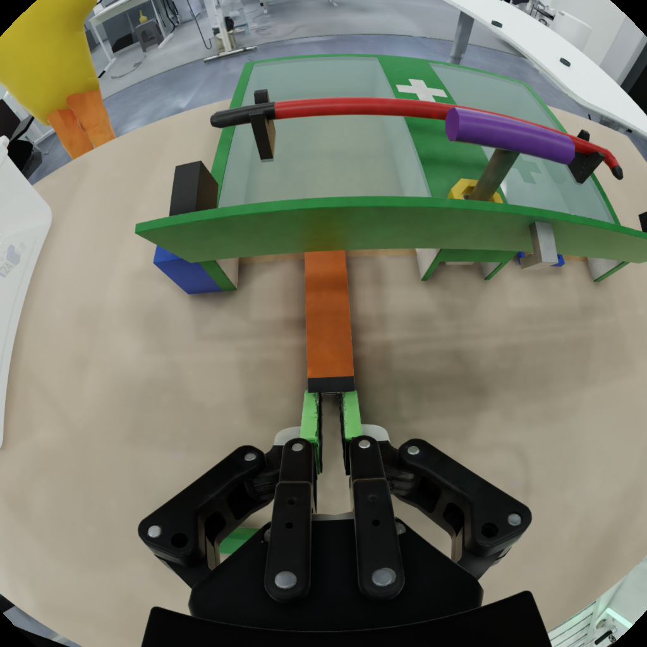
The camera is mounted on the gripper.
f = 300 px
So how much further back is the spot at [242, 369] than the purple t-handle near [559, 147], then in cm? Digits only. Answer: 8.8
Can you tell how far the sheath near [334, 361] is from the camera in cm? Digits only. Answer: 15.4
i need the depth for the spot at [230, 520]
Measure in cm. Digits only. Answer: 9.4
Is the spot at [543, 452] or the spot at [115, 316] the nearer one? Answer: spot at [543, 452]
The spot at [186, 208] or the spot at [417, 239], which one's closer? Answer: spot at [186, 208]
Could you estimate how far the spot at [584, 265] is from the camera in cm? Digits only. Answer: 19.4
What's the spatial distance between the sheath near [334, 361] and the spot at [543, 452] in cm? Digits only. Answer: 16.3
